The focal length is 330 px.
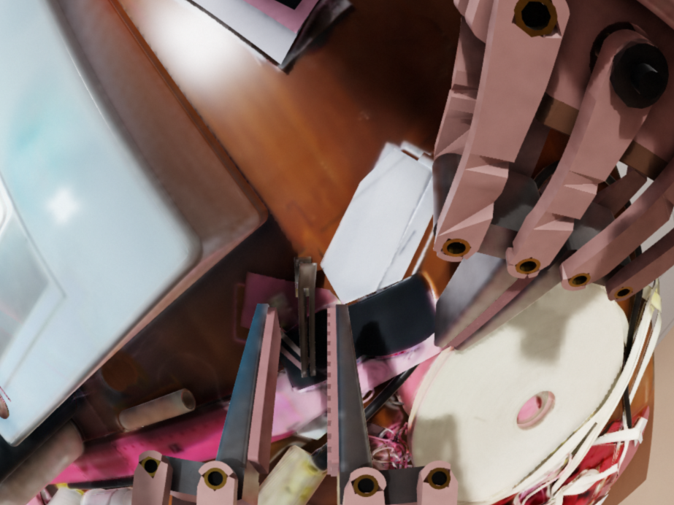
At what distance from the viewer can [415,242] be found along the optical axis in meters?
0.161

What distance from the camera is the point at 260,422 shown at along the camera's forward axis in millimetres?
84

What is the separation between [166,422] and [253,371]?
13.4 cm

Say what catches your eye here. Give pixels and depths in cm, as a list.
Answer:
- white paper slips [373,213]: 15.6 cm
- metal clip [303,282]: 15.3 cm

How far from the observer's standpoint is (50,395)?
3.16 inches

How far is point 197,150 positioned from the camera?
4.38 inches

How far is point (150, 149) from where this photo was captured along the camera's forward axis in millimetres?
75

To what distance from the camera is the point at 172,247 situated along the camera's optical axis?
0.072 metres

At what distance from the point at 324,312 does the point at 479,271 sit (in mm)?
90

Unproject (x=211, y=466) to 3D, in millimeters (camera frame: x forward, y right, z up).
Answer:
(67, -31, -54)

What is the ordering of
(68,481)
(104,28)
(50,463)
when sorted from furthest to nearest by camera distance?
(68,481), (50,463), (104,28)

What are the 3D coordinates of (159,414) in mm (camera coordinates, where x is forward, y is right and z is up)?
(162, -105, -97)

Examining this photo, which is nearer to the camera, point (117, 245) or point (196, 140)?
point (117, 245)

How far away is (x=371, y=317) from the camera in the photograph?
0.164m

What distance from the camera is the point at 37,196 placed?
0.067 metres

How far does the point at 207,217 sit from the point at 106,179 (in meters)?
0.030

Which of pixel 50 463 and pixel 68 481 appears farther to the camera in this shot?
pixel 68 481

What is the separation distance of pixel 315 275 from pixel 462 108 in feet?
0.342
